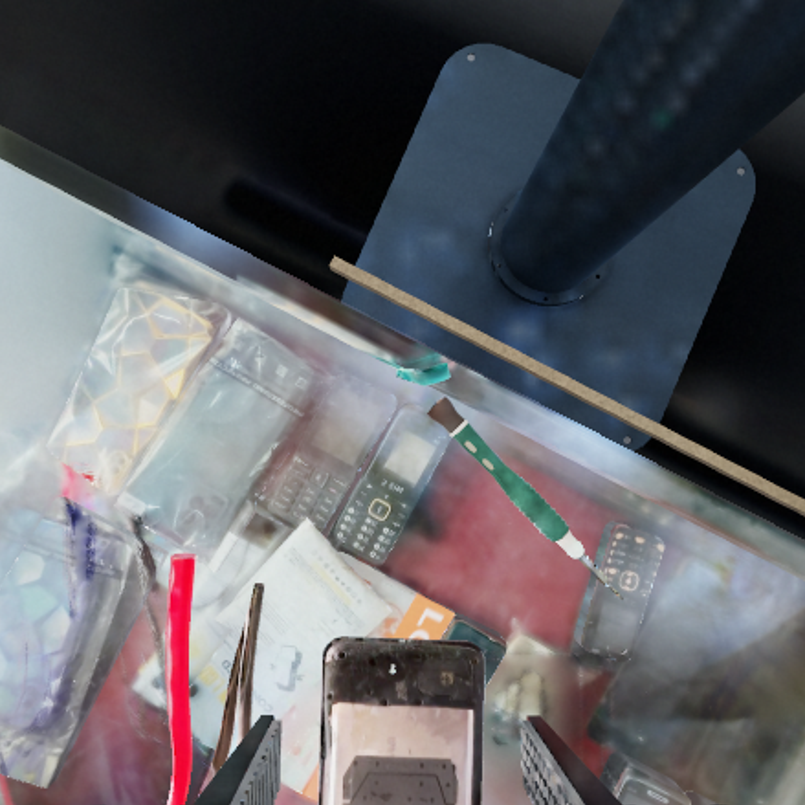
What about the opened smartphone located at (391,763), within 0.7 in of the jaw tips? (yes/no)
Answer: no
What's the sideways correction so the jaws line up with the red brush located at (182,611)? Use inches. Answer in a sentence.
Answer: It comes to 3.7 in to the left.
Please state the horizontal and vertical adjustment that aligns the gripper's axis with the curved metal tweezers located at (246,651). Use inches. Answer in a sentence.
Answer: Shift it 2.6 in to the left and 0.7 in up.
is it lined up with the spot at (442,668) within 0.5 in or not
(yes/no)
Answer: no
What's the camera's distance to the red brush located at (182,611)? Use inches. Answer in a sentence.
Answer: I'd say 8.1 in.
